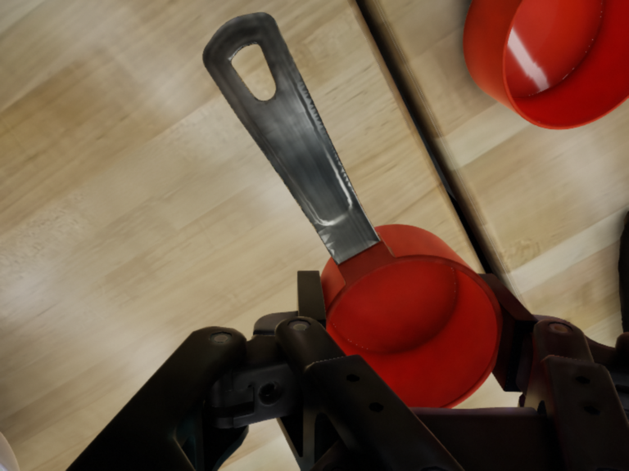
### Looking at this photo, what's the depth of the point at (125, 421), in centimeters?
8.8 cm

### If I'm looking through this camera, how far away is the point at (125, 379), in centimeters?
36.0 cm

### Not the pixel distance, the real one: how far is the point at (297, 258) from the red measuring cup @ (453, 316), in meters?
0.170 m

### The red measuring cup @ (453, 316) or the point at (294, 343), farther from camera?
the red measuring cup @ (453, 316)

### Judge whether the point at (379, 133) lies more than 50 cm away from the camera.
no

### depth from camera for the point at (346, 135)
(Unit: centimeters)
29.4 cm

